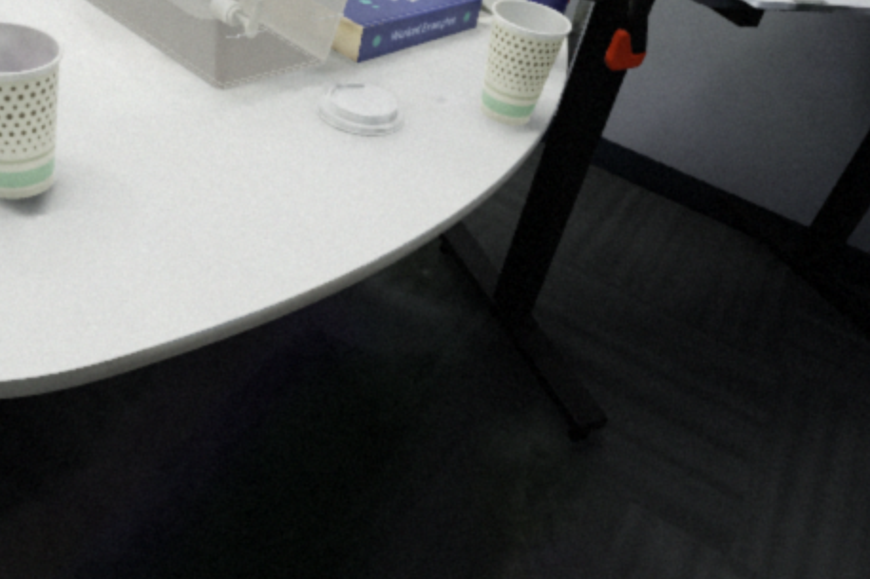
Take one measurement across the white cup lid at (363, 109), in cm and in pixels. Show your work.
Real span ~ 9.2 cm
Edges: (317, 100), (404, 118)
Span in pixels = sqrt((404 - 317)**2 + (118 - 100)**2) = 89 px
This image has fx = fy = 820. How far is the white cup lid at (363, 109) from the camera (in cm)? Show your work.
Distance from the camera = focal length * real span / span in pixels = 820 * 9.2 / 89 = 84.8 cm
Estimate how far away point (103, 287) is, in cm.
58.3
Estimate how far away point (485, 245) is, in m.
1.992
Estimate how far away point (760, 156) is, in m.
2.171
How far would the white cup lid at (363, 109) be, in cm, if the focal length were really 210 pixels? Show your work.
Distance from the camera = focal length * real span / span in pixels = 210 * 9.2 / 89 = 21.7 cm
